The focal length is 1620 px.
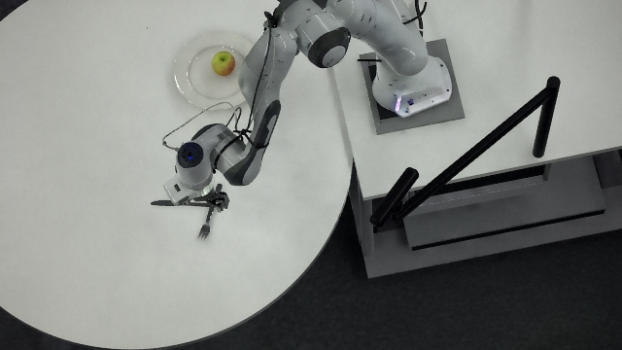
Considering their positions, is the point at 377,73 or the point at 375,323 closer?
the point at 377,73

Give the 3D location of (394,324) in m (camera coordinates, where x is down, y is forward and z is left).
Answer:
(0.472, 5.116, -0.263)

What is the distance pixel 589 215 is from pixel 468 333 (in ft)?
1.759

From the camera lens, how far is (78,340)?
436.8 centimetres

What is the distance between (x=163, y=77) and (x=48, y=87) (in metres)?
0.336

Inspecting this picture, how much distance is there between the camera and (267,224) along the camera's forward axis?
448.0cm

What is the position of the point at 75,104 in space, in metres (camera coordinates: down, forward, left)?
(-0.203, 4.650, 0.678)

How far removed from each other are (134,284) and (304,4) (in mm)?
955

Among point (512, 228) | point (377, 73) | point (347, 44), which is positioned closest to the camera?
point (347, 44)

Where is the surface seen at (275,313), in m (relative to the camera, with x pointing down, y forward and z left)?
(0.441, 5.146, 0.113)

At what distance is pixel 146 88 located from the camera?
4.661m

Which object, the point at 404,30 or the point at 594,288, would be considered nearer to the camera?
the point at 404,30

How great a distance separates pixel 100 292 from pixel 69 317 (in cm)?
10.8

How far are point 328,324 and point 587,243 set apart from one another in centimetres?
87.6

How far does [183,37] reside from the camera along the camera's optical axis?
4723mm

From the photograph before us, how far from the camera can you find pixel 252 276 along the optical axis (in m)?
4.421

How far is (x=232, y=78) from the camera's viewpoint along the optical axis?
15.260ft

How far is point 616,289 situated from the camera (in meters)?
5.134

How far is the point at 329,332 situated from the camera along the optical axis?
16.779 ft

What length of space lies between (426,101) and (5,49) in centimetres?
124.4

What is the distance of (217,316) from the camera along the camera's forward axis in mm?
4379

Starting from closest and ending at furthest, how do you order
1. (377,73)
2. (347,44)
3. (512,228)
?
(347,44), (377,73), (512,228)

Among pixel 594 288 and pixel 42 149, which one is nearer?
pixel 42 149
